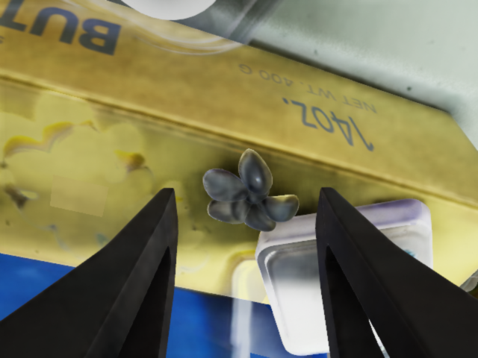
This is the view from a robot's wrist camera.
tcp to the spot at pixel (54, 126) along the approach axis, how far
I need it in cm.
0.7 centimetres

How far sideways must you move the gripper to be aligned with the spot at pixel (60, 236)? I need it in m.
left: 0.055 metres

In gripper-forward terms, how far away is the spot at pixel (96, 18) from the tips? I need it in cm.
5.0 centimetres

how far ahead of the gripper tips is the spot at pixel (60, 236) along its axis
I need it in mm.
7 millimetres

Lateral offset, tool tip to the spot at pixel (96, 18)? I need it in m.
left: 0.045 metres

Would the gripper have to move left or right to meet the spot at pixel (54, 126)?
left

